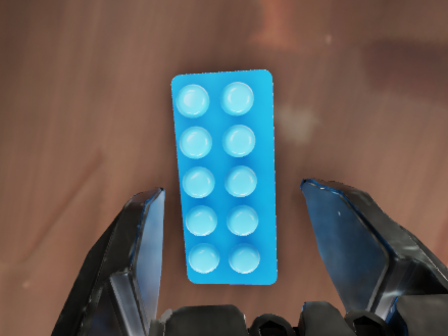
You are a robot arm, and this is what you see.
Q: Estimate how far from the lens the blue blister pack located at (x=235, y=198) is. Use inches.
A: 4.7 in.
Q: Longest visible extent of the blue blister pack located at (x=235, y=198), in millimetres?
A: 91 mm.
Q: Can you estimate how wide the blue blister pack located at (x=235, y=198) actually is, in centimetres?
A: 4.0 cm.
